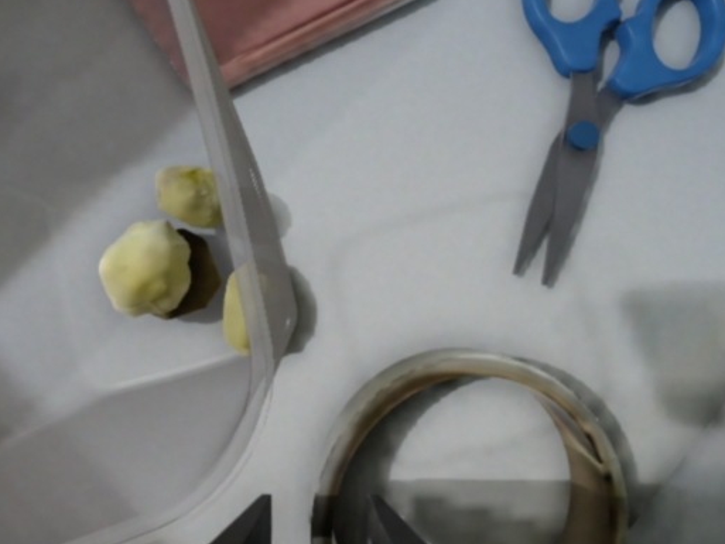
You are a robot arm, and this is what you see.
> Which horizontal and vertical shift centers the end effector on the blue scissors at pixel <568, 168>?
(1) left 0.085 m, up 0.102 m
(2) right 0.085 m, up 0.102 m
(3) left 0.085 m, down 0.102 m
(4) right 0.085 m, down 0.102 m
(2) right 0.085 m, up 0.102 m
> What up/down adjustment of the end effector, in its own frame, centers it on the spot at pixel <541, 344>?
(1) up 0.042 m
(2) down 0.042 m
(1) up 0.042 m
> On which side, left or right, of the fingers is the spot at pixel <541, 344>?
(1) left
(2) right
(2) right
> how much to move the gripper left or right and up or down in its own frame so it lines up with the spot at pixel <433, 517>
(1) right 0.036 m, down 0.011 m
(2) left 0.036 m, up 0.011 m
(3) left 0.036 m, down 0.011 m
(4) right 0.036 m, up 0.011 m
(1) right 0.036 m, down 0.011 m
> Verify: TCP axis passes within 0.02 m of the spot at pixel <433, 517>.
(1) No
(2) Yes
(1) No
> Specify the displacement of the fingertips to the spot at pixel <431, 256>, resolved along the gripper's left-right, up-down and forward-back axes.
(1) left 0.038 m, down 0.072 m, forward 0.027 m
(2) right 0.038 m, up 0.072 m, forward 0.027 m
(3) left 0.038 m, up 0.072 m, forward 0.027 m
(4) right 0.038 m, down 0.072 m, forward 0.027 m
(2) right 0.038 m, up 0.072 m, forward 0.027 m
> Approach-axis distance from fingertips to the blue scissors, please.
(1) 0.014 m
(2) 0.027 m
(2) 0.027 m
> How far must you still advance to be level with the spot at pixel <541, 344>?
0.023 m
